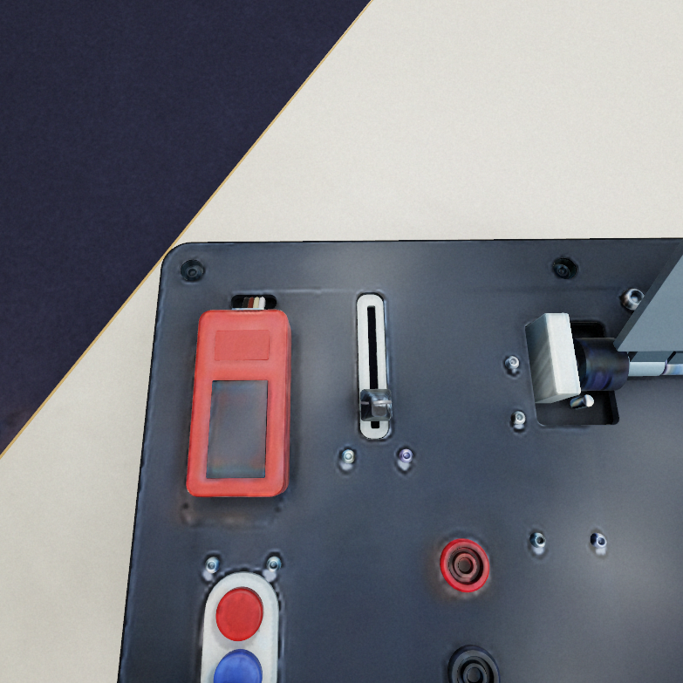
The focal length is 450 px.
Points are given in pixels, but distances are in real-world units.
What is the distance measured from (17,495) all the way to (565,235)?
0.955 ft

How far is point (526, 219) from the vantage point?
9.43 inches

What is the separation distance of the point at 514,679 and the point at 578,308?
0.10m

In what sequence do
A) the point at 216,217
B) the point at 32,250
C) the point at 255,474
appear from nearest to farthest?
the point at 255,474 → the point at 216,217 → the point at 32,250

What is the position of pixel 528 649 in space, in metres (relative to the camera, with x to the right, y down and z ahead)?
(0.047, 0.078, 0.114)

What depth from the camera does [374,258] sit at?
0.471 feet

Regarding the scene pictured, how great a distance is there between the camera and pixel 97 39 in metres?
1.20

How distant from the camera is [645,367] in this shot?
129 millimetres

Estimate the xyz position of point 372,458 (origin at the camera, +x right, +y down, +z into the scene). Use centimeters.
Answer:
(0.9, 3.3, 12.6)

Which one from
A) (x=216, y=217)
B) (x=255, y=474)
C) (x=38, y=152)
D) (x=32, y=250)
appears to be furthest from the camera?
(x=38, y=152)

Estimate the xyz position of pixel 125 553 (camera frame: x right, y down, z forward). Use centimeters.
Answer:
(-9.3, 9.1, 19.1)

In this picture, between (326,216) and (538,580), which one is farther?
(326,216)

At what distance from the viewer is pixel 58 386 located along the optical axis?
0.21 m

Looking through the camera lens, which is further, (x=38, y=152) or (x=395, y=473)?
(x=38, y=152)

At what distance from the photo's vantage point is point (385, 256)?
14.4 centimetres

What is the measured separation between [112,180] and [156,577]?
1.18m

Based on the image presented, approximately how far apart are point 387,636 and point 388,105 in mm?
255

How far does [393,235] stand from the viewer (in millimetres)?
235

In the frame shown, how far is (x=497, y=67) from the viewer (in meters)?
0.27

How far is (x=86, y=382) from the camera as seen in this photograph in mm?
211

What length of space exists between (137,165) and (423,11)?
1.01 m

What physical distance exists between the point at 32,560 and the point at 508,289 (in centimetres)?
22.0

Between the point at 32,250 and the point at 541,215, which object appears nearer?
the point at 541,215
